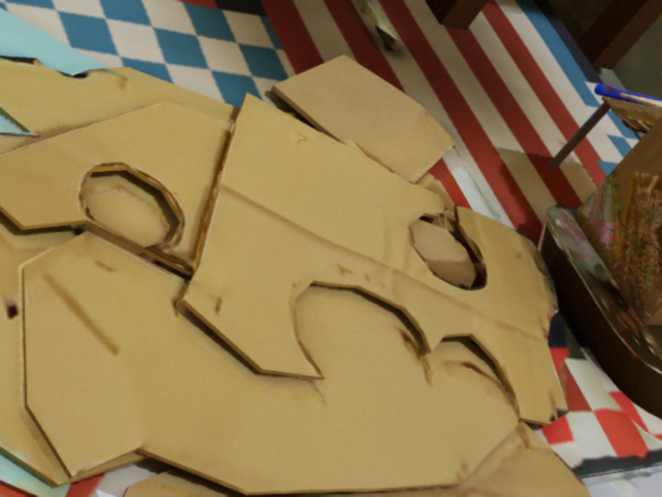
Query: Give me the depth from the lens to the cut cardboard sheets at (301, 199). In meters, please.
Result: Approx. 0.729 m.
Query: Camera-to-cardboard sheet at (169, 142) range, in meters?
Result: Approx. 0.704 m.
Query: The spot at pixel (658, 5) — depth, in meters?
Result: Approx. 1.154 m.
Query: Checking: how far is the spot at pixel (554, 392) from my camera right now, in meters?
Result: Approx. 0.748 m.
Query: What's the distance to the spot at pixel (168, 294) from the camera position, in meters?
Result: Approx. 0.619 m.
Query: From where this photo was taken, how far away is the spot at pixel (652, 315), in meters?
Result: Approx. 0.812 m.
